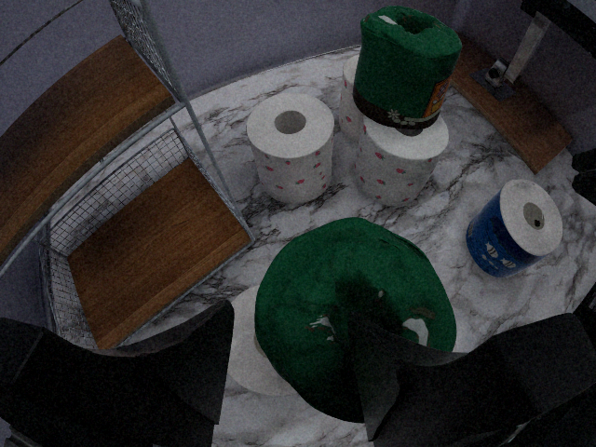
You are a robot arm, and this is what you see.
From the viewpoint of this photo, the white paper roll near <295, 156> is 0.309 metres away.
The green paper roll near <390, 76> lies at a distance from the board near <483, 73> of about 0.474 metres.
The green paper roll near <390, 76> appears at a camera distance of 0.259 metres.
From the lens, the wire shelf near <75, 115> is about 0.173 metres away.
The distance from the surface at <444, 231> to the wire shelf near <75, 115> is 0.461 metres.
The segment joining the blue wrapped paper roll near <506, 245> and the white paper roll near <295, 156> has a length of 0.277 metres.
